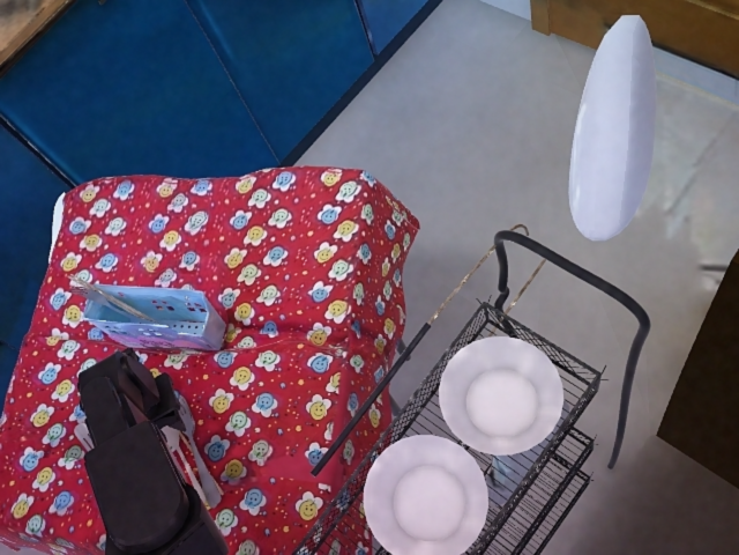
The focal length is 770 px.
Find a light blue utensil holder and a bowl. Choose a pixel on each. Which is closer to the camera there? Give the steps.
Light blue utensil holder: at (171, 337), depth ≈ 126.3 cm
Bowl: at (514, 378), depth ≈ 104.1 cm
Comparison: 104.1 < 126.3
Closer to the camera: bowl
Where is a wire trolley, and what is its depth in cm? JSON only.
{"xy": [512, 237], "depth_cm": 100.6}
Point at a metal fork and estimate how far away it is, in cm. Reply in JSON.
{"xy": [92, 296], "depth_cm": 124.8}
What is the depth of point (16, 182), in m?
1.60
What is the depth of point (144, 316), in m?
1.32
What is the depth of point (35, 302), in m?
1.82
